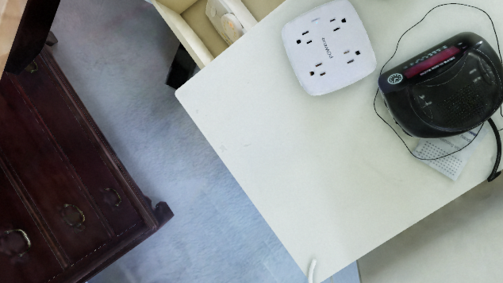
Prompt: How wide must the gripper open to fit around the white power strip seen at (323, 45)?
Response: Approximately 0.102 m.

Prompt: camera to the white power strip seen at (323, 45) distance pls
Response: Its depth is about 0.426 m.

